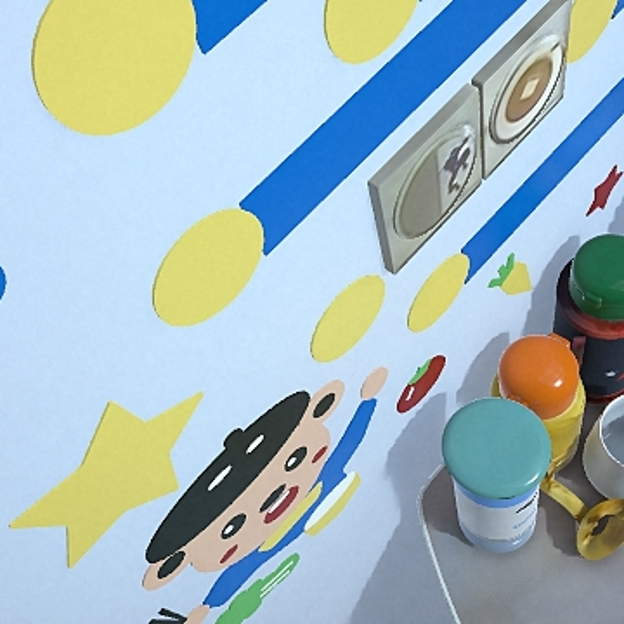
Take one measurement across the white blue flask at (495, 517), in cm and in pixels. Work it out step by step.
Actual size ≈ 6.6 cm
Edge pixels: (457, 516), (535, 519)
Size in the image = √((535 - 457)² + (519 - 516)²) = 78 px
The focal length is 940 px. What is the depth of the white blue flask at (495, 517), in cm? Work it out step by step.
Depth = focal length × actual size / size in the image = 940 × 6.6 / 78 = 79.5 cm
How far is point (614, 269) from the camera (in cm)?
76.4
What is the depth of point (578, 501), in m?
0.85
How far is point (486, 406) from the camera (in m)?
0.73
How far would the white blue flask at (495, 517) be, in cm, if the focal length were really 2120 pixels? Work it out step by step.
Depth = focal length × actual size / size in the image = 2120 × 6.6 / 78 = 179.4 cm
